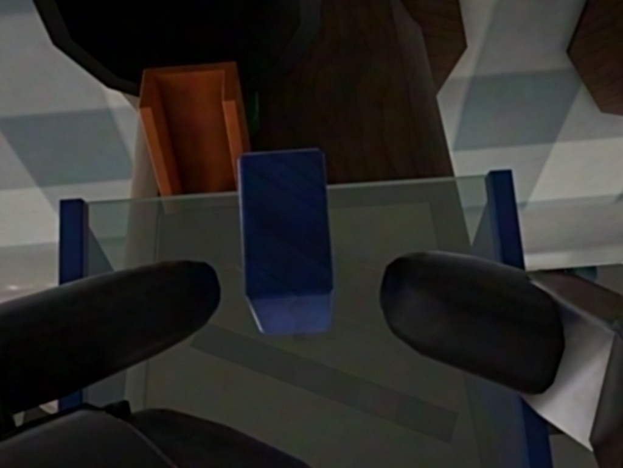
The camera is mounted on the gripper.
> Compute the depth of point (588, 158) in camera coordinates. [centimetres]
Approximately 34.6 cm
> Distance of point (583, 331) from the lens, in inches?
Approximately 3.0 in
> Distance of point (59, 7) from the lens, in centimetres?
Approximately 14.3 cm
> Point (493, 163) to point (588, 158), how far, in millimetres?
Approximately 52 mm
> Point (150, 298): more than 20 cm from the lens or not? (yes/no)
No
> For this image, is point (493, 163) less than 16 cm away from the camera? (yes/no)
No
